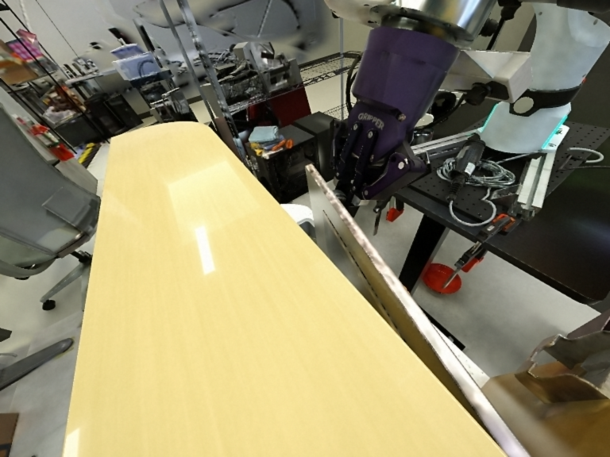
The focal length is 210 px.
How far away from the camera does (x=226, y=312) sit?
0.123 meters

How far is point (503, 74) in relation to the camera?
174mm

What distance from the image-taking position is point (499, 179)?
0.518 metres

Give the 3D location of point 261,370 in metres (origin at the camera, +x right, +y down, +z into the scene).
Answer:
(-0.021, 0.070, 0.101)

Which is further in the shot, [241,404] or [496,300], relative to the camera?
[496,300]

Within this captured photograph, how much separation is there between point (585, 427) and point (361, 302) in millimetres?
234

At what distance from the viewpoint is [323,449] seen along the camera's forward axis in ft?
0.266

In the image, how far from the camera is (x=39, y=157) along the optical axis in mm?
1062

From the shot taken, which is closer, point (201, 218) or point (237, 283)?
point (237, 283)

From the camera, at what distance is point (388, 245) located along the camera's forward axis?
1304 millimetres

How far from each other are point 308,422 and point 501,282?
1.411 metres

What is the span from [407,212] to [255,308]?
1550mm

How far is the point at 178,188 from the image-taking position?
22.5 centimetres

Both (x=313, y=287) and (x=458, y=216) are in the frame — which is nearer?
(x=313, y=287)

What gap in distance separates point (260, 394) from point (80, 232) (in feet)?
5.039

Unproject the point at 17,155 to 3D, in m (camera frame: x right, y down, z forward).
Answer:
(-1.319, -0.334, 0.952)

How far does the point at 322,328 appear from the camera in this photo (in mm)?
110
